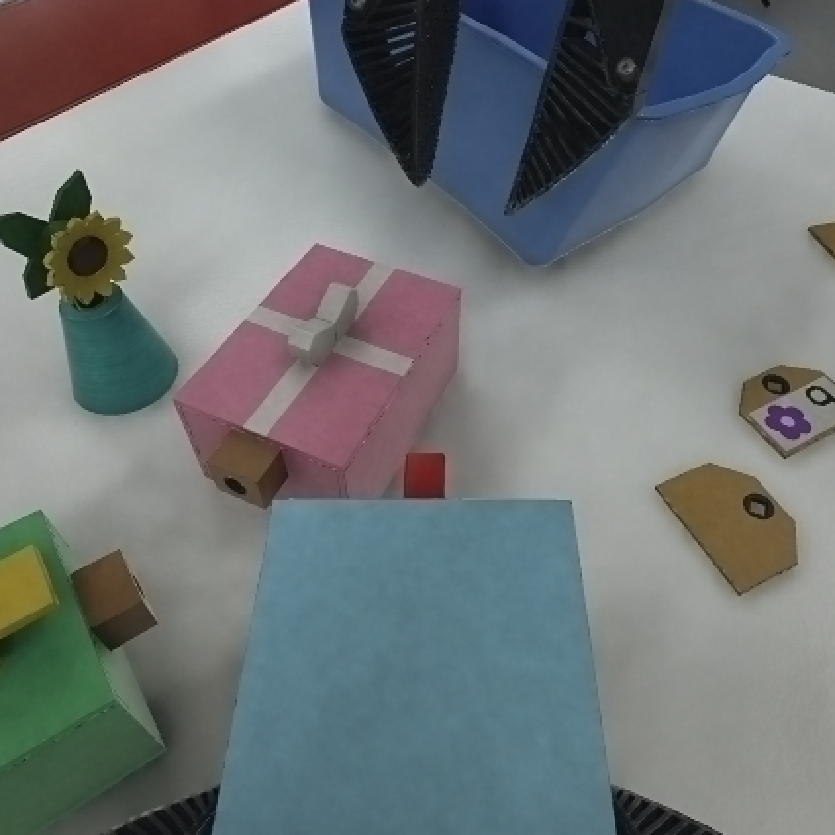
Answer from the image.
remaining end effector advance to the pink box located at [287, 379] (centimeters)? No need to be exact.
10 centimetres.

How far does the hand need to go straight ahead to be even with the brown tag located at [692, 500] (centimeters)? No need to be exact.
12 centimetres.

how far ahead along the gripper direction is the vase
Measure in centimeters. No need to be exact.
14 centimetres.

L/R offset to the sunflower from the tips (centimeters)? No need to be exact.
14 centimetres left.

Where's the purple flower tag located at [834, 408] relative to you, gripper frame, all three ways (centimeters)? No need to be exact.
19 centimetres right; 7 centimetres up; 16 centimetres forward.

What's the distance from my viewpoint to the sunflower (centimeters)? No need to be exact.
27 centimetres.

